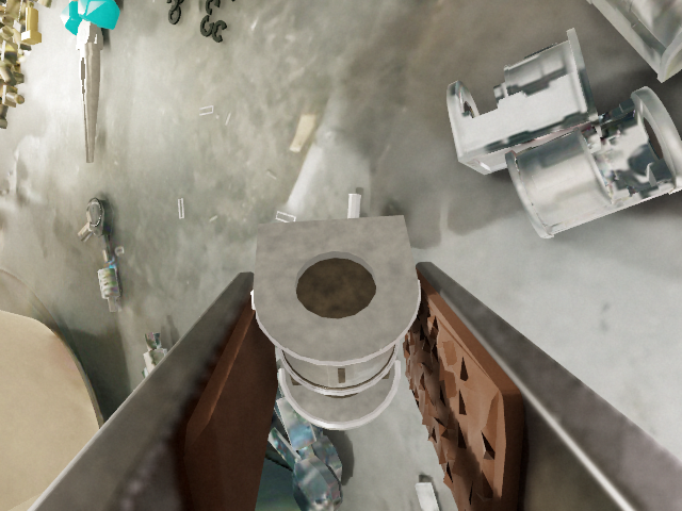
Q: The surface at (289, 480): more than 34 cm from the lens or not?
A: No.
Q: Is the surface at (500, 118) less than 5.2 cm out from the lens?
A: No.
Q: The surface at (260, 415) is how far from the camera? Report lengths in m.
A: Approximately 0.066 m.
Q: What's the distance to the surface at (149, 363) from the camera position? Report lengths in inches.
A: Looks like 9.2 in.
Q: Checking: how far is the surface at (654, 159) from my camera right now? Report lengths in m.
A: It's roughly 0.117 m from the lens.
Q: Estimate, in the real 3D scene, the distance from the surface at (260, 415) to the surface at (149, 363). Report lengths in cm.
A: Around 19.6 cm.
